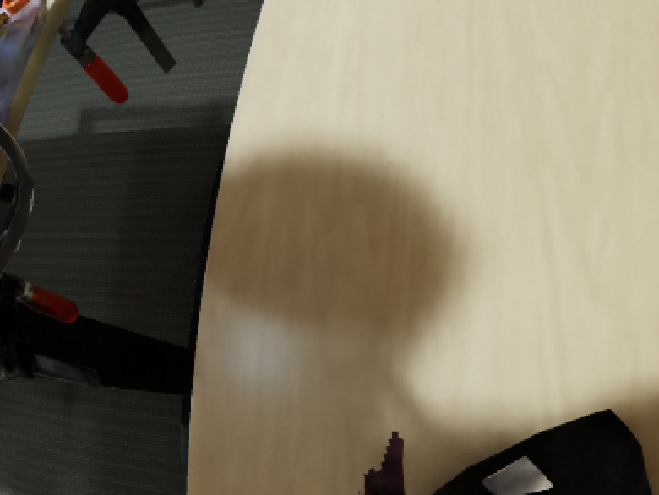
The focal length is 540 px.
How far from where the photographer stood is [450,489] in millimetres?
231

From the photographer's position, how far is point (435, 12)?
34.8 centimetres

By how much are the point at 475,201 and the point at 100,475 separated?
1.12m

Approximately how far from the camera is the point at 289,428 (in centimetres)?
28.3

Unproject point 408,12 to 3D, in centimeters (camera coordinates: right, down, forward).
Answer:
(4.9, -16.4, 35.2)

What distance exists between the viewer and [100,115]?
54.14 inches

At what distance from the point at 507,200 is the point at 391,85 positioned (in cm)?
10.6

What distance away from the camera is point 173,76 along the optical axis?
1360mm

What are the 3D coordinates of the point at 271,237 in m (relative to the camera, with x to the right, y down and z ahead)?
(-0.034, -0.006, 0.319)

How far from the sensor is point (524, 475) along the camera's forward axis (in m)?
0.21

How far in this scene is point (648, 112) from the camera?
0.975 ft

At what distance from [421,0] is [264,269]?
0.21 meters

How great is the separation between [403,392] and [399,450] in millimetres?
80

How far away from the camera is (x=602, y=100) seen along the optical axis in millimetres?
305

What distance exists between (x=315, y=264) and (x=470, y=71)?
0.16 meters

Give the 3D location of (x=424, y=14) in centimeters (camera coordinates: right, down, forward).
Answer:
(6.0, -16.3, 34.9)

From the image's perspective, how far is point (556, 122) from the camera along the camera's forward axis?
30.6 centimetres

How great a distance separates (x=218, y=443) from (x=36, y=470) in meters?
1.14
